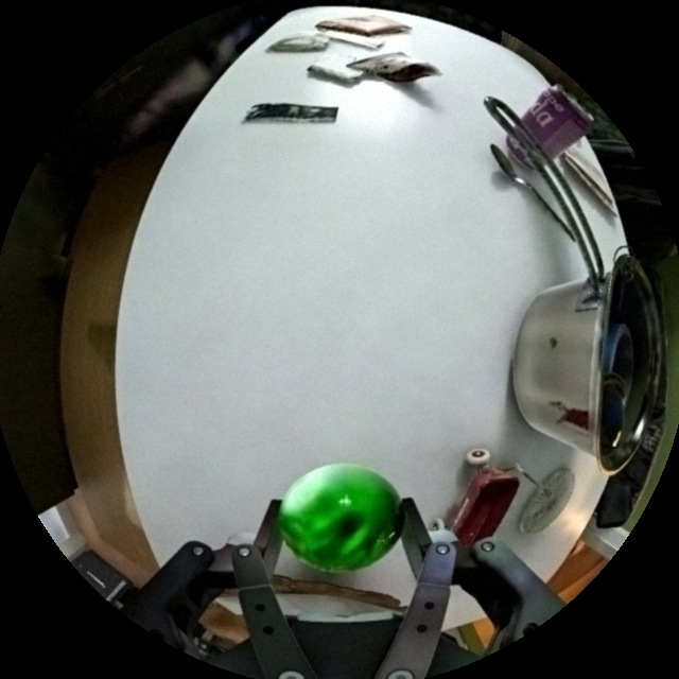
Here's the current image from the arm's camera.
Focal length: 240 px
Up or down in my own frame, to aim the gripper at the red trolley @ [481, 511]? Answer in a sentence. To aim directly at the red trolley @ [481, 511], the end effector must shift, in its own frame, down.
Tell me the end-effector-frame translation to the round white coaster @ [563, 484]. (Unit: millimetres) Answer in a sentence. The fingertips will meet the round white coaster @ [563, 484] after a gripper-frame move of 288 mm to the right, 93 mm down and 58 mm forward.
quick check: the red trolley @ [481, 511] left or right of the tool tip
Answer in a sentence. From the hand's current position, the red trolley @ [481, 511] is to the right.
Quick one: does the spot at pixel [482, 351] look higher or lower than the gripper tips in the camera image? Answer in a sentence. The spot at pixel [482, 351] is higher in the camera image.
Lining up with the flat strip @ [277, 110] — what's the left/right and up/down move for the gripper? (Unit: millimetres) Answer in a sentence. Depth aside, aligning with the flat strip @ [277, 110] needs a move of 72 mm to the left and 354 mm up.
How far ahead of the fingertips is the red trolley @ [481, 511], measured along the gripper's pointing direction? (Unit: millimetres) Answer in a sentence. The forward offset of the red trolley @ [481, 511] from the gripper's fingertips along the approach axis is 41 mm.
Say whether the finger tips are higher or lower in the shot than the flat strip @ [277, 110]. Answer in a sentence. The finger tips are lower in the shot.
